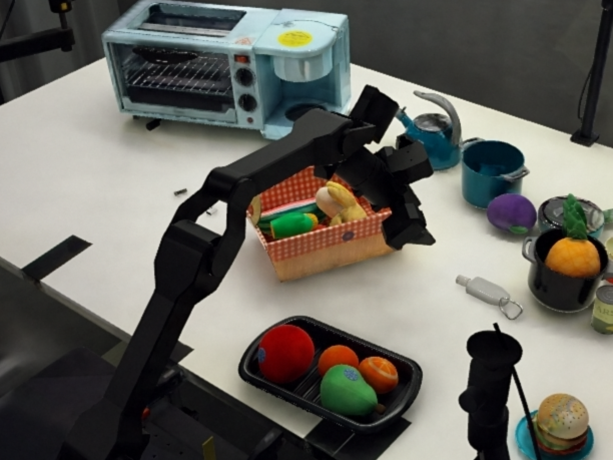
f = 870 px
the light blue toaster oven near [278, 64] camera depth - 166 centimeters
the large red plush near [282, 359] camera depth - 118 centimeters
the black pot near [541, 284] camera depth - 129 centimeters
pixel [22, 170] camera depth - 174 centimeters
